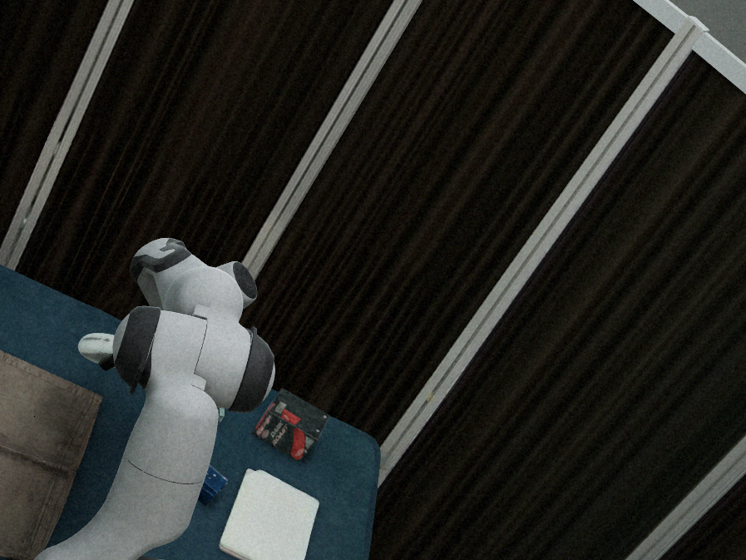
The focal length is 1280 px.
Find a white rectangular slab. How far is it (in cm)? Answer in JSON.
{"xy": [266, 523], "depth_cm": 237.5}
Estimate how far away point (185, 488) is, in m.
1.618
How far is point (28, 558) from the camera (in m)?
2.095
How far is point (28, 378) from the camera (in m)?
2.378
